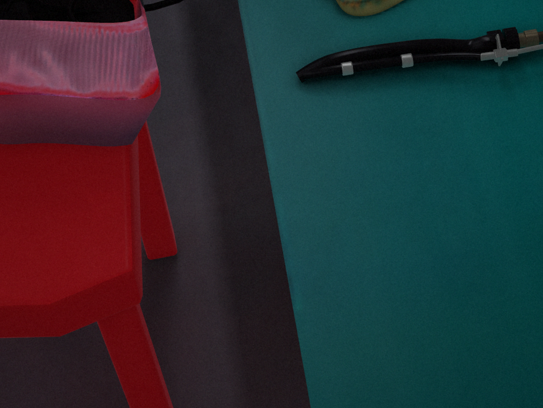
### What is the depth value of the black soldering iron at x=337, y=65?
Close to 3.3 ft.

### What is the depth value of the point at x=150, y=91?
Close to 4.1 ft.

### What is the depth value of the point at x=69, y=71?
Close to 4.1 ft.

